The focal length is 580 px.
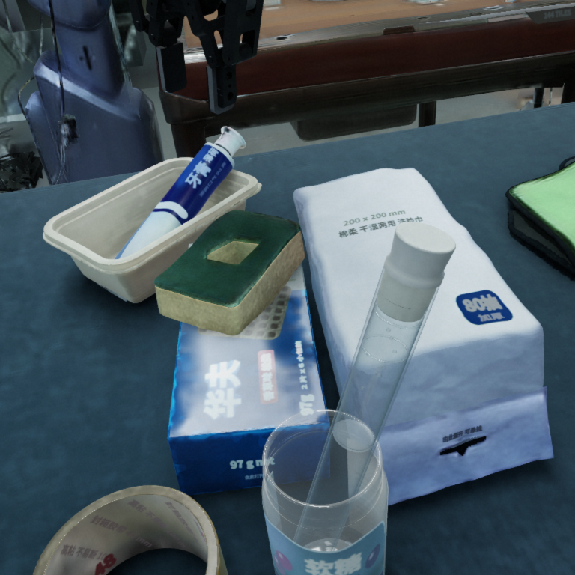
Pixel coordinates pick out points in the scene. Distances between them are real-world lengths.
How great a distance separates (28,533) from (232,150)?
1.242ft

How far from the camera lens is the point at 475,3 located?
4.389 ft

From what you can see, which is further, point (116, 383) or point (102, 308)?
point (102, 308)

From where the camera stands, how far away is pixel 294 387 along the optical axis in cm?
35.8

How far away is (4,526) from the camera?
0.36 meters

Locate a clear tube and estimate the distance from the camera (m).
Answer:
[347,431], 0.232 m

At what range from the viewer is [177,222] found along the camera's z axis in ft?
1.81

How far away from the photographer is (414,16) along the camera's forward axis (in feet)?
4.23

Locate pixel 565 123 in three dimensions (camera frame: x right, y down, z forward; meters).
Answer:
(0.364, -0.214, 0.763)

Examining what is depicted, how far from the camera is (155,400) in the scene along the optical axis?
432 mm

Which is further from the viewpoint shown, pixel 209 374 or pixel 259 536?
pixel 209 374

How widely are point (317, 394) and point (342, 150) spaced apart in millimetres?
473

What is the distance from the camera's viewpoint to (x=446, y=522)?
338mm

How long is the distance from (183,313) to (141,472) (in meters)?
0.11

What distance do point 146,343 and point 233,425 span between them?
173 mm

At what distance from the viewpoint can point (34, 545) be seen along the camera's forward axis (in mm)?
347

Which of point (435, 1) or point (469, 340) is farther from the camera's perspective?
point (435, 1)

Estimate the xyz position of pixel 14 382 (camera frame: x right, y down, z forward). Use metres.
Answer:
(-0.215, 0.075, 0.459)

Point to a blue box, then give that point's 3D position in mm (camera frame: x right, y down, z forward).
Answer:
(227, 418), at (-35, 77, 342)
